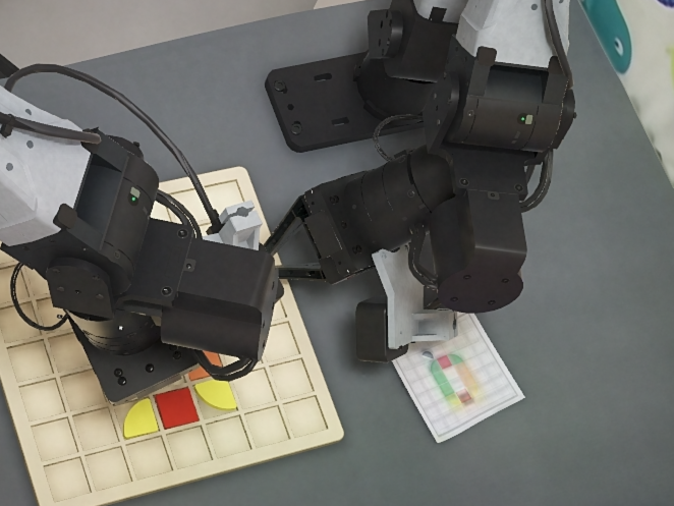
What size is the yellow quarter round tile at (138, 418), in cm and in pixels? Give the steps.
Actual size ≈ 2.2 cm
Edges: (124, 422), (154, 414)
Size in the image = √((154 - 124)² + (422 - 414)²) = 31 px
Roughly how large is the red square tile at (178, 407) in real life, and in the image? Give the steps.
Actual size ≈ 2.6 cm
Edges: (159, 412), (194, 403)
Size in the image = √((194 - 159)² + (412 - 403)²) = 36 px
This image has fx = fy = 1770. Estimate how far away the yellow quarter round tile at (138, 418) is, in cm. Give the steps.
Distance = focal length · actual size / size in the image = 1770 · 2.2 / 31 = 125.6 cm
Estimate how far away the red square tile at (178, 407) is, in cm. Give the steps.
Distance = focal length · actual size / size in the image = 1770 · 2.6 / 36 = 127.8 cm
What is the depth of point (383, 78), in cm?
134.3
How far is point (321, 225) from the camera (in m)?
1.213
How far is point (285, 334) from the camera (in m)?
1.288
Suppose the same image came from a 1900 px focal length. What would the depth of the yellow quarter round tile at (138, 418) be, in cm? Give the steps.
Distance = focal length · actual size / size in the image = 1900 · 2.2 / 31 = 134.8 cm
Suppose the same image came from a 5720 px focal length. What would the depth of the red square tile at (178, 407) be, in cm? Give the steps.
Distance = focal length · actual size / size in the image = 5720 · 2.6 / 36 = 413.1 cm
